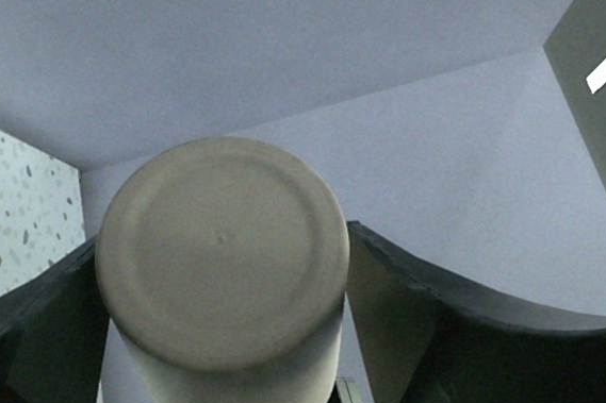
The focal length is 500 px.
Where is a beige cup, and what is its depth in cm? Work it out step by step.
Pixel: (200, 282)
Endpoints: (97, 282), (343, 307)
Apparent span = √((343 − 97)² + (307 − 282)²) = 247 px
Physical span ≈ 5.6 cm
Depth = focal length × physical span ÷ apparent span = 500 × 5.6 ÷ 247 = 11.3 cm
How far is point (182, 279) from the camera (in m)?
0.11
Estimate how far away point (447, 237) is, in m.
0.89
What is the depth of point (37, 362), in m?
0.09
